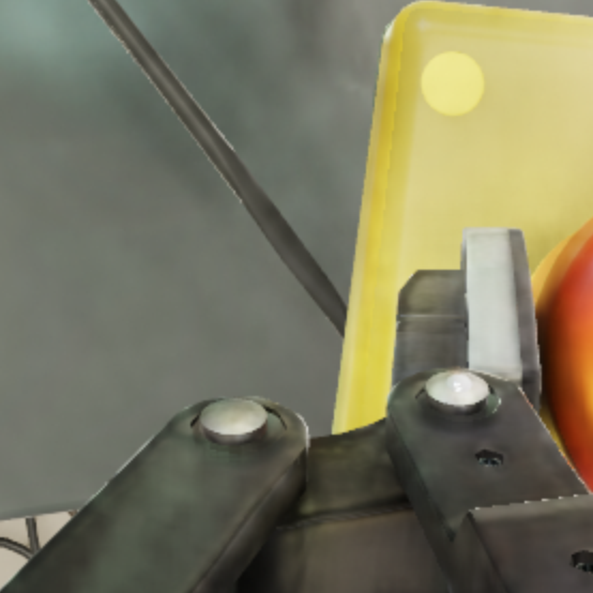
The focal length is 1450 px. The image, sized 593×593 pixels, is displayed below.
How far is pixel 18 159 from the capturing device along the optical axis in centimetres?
32.4

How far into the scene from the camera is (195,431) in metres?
0.119

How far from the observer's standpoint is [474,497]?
110mm

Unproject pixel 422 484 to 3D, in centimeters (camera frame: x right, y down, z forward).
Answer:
(1.0, 1.4, 11.2)

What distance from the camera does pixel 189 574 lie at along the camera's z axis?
0.103m

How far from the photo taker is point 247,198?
0.266m

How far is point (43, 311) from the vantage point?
0.327 m

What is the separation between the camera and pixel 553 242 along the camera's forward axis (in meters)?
0.181

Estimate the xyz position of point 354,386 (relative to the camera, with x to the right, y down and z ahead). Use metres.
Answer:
(0.007, 0.011, 0.188)

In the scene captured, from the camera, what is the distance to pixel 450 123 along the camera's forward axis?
0.181 meters

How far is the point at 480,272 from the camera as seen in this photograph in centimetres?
14.9

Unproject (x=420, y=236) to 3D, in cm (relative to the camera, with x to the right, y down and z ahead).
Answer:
(1.6, -0.8, 18.3)
